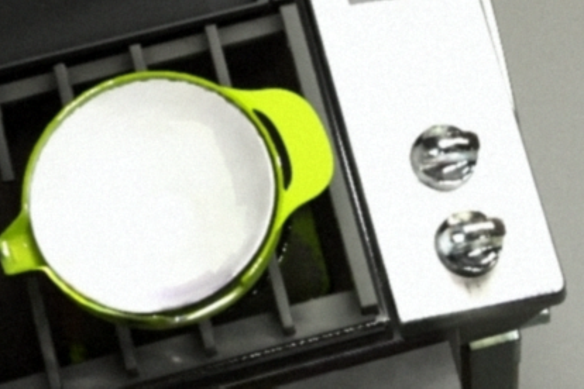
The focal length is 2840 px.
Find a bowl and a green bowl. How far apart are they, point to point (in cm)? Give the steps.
Bowl: at (110, 212), depth ≈ 208.3 cm
Green bowl: at (309, 143), depth ≈ 203.6 cm
Gap in the image plane ≈ 15.7 cm
Depth gap = 208.3 - 203.6 = 4.7 cm
Straight-line distance = √(gap in the image plane² + depth gap²) = √(15.7² + 4.7²) = 16.4 cm
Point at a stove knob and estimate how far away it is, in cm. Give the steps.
Position in the image: (477, 248)
Edge pixels: (435, 231), (500, 254)
Apparent span = √((500 - 435)² + (254 - 231)²) = 69 px
True span ≈ 5.1 cm
Distance = focal length × true span / apparent span = 2840 × 5.1 / 69 = 209.9 cm
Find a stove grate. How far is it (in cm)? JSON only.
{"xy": [230, 343], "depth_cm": 208.5}
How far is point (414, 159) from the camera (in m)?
2.133
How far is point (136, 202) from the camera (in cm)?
209.5
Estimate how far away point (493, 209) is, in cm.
214.7
